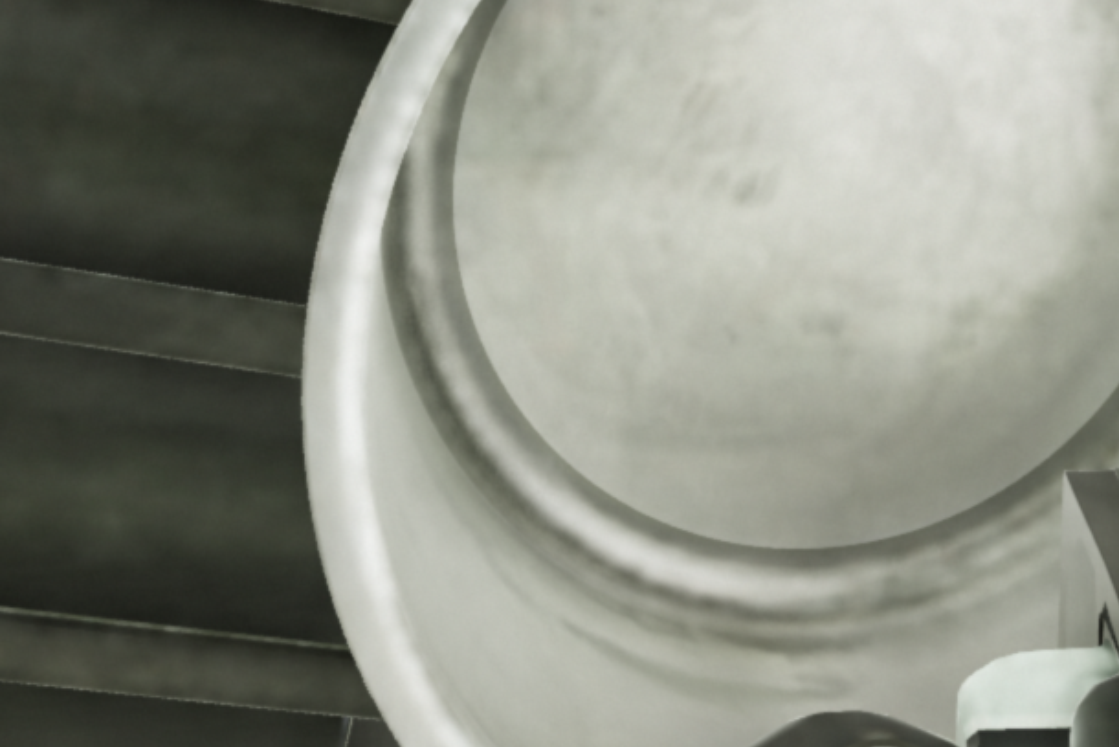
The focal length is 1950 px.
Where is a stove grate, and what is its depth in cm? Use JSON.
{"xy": [28, 650], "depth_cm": 27.3}
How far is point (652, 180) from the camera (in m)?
0.268
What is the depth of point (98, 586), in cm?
30.4
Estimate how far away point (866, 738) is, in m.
0.117
